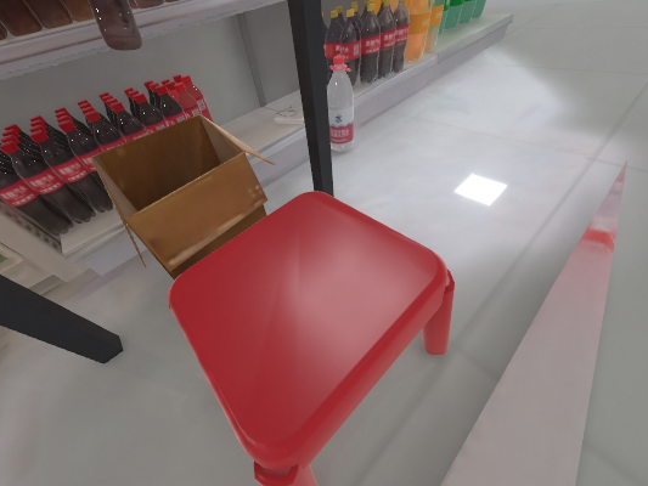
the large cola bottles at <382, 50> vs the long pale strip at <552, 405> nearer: The long pale strip.
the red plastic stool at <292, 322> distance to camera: 249 millimetres.
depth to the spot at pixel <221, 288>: 282 millimetres.
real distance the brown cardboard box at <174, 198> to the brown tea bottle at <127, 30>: 280 millimetres.
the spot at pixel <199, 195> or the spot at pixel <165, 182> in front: The spot at pixel <199, 195>.
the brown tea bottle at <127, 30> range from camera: 364 millimetres.
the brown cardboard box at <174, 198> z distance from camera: 396 millimetres.
